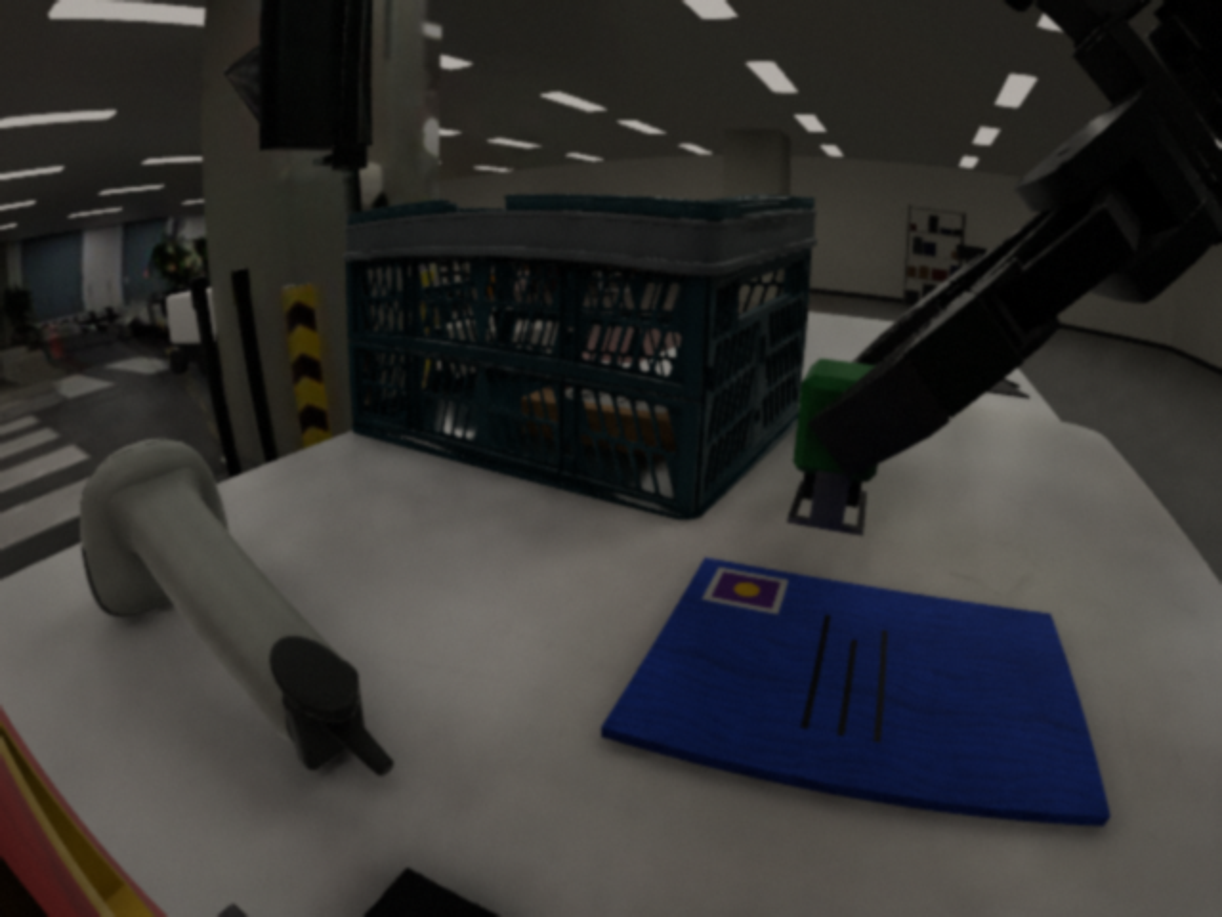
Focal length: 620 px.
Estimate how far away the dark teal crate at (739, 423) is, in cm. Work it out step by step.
Physical span ≈ 17.0 cm
Edge pixels: (578, 494), (580, 195)
Apparent span = √((580 − 578)² + (494 − 195)²) = 299 px
Distance from the camera = focal length × physical span ÷ apparent span = 620 × 17.0 ÷ 299 = 35.3 cm
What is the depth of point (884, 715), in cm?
17.8
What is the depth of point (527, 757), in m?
0.174
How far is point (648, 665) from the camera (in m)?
0.209
